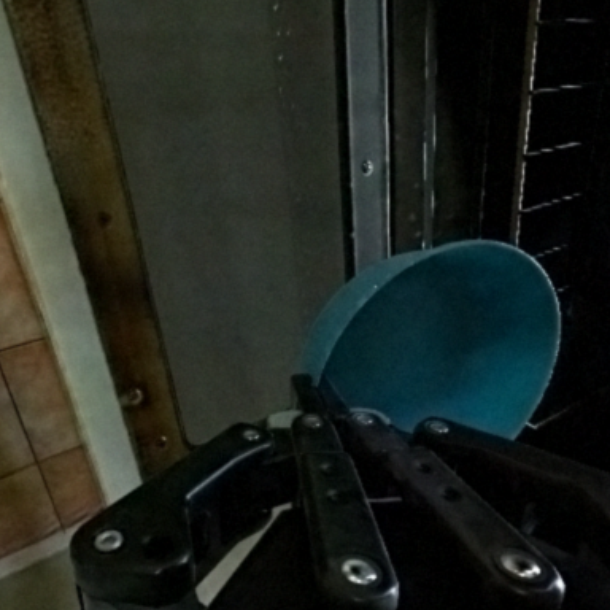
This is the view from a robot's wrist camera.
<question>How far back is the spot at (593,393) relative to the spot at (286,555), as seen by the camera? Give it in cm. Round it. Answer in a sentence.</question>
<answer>Depth-wise, the spot at (593,393) exceeds the spot at (286,555) by 25 centimeters.</answer>
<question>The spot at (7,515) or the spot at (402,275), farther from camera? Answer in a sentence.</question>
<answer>From the camera's viewpoint, the farther of the spot at (7,515) and the spot at (402,275) is the spot at (7,515).</answer>
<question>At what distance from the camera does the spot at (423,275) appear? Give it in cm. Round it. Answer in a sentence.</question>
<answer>Along the camera's viewing axis, the spot at (423,275) is 21 centimeters out.</answer>
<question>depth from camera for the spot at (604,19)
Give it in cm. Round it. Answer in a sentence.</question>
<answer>The estimated depth of the spot at (604,19) from the camera is 25 centimeters.</answer>
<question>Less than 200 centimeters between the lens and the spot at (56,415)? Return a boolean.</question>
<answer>true</answer>
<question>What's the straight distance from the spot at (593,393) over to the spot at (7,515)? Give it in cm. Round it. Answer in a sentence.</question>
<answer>Measured in 3D, the distance from the spot at (593,393) to the spot at (7,515) is 138 centimeters.</answer>
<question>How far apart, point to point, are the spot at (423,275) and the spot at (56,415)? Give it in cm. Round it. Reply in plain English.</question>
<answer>Straight-line distance, the spot at (423,275) to the spot at (56,415): 121 centimeters.</answer>
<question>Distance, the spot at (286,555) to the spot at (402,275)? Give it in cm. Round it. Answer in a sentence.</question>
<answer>The actual distance between the spot at (286,555) and the spot at (402,275) is close to 15 centimeters.</answer>
